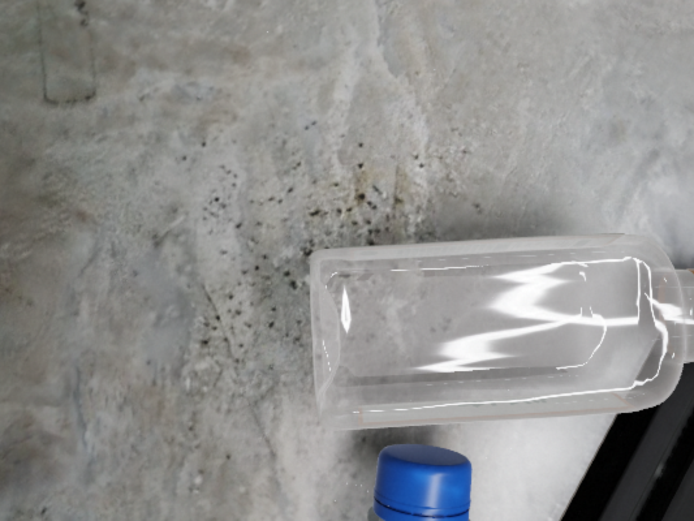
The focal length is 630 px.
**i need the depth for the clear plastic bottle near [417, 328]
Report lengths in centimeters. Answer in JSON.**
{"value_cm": 17.9}

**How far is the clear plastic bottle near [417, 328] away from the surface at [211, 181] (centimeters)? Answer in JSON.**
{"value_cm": 10.0}

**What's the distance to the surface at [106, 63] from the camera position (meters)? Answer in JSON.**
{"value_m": 0.236}

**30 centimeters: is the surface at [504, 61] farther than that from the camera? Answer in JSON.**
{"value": false}

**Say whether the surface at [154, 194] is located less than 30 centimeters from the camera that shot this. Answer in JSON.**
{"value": true}

